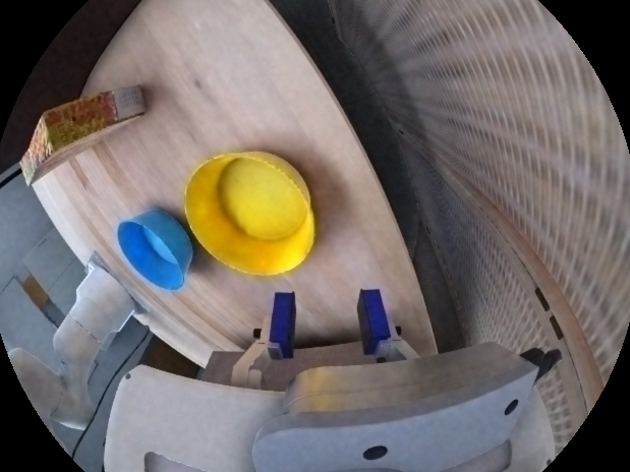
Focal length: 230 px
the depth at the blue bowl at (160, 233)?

The depth is 21.0 centimeters.

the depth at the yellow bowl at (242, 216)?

The depth is 22.4 centimeters.

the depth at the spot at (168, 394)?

The depth is 6.3 centimeters.

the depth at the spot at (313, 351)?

The depth is 28.3 centimeters.

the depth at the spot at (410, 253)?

The depth is 119.0 centimeters.

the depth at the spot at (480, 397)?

The depth is 3.5 centimeters.

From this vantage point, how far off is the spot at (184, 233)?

24.8 centimeters or so.

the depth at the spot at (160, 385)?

Somewhere near 6.5 centimeters.

